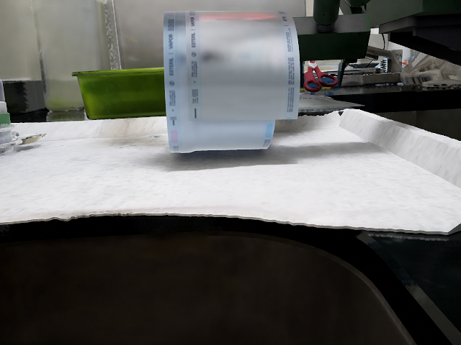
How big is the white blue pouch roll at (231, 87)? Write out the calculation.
Physical size: about 12.4 cm
Endpoints: (229, 10), (234, 149)
Apparent size = sqrt((234 - 229)^2 + (149 - 10)^2) = 139 px
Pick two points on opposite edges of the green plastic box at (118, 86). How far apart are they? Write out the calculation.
Physical size: about 7.1 cm
Endpoints: (117, 69), (120, 117)
Apparent size = sqrt((120 - 117)^2 + (117 - 69)^2) = 48 px
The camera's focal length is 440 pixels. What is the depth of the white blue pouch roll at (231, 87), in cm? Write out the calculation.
Distance = focal length * physical size / apparent size = 440 * 12.4 / 139 = 39.3 cm
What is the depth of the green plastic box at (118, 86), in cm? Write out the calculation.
Distance = focal length * physical size / apparent size = 440 * 7.1 / 48 = 65.1 cm
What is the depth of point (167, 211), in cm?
26.7
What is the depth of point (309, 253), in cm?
26.1
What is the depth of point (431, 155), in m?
0.329
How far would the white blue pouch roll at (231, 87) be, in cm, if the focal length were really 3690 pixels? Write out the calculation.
Distance = focal length * physical size / apparent size = 3690 * 12.4 / 139 = 329.2 cm
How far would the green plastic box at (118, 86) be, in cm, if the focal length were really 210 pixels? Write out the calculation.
Distance = focal length * physical size / apparent size = 210 * 7.1 / 48 = 31.1 cm
